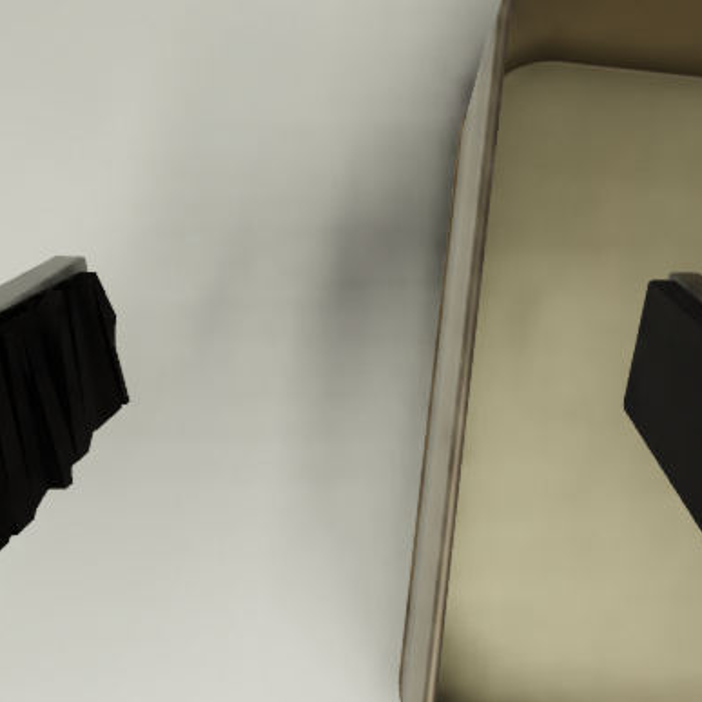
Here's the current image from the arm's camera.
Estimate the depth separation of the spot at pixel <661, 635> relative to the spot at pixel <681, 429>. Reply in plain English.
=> Roughly 8.6 cm.
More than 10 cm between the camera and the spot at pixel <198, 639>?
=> Yes
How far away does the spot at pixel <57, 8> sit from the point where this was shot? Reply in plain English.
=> Estimated at 18.2 cm.
